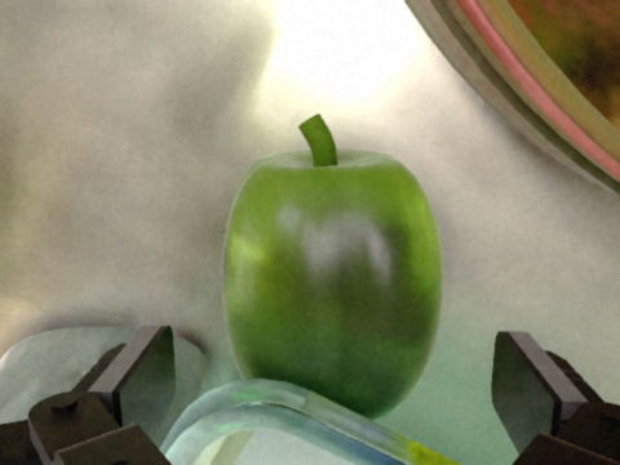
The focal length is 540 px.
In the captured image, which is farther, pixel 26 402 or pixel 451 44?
pixel 26 402

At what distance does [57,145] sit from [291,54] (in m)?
0.11

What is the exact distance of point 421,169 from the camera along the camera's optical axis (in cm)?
23.8

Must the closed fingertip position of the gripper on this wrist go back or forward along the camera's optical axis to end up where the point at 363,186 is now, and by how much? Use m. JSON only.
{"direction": "forward", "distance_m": 0.019}

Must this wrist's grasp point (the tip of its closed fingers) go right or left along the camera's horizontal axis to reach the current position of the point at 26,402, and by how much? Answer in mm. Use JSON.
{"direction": "left", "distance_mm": 122}

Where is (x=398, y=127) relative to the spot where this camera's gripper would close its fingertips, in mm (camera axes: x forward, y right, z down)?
(81, 32, -78)

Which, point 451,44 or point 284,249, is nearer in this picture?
point 284,249

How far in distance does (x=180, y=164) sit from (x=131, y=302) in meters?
0.07

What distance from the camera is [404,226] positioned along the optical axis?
0.17m

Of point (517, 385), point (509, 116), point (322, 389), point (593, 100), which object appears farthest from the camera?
point (509, 116)

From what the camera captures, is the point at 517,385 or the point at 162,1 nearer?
the point at 517,385

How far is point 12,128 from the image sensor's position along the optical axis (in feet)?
0.76

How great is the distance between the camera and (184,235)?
245 mm

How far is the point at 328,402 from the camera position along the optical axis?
176 mm

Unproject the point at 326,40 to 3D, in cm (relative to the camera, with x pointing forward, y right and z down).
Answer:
(22.2, 0.7, -7.8)

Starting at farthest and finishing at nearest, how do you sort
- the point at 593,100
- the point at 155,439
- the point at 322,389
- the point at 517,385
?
the point at 155,439 → the point at 322,389 → the point at 593,100 → the point at 517,385

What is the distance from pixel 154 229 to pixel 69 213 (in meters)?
0.04

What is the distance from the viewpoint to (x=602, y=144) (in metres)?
0.16

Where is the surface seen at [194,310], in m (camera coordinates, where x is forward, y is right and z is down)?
(0.256, -0.054, 0.037)

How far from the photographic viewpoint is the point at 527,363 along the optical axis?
0.12 meters

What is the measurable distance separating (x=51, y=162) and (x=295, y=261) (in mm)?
134

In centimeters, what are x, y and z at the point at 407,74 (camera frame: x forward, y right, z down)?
(22.6, 4.1, -6.6)

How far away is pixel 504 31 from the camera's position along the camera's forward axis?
14.7 cm

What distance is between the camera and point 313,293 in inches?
6.61

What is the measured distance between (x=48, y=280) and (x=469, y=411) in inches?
8.38

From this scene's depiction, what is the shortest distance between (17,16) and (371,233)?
6.70 inches

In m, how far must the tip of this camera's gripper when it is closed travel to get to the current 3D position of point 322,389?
0.03
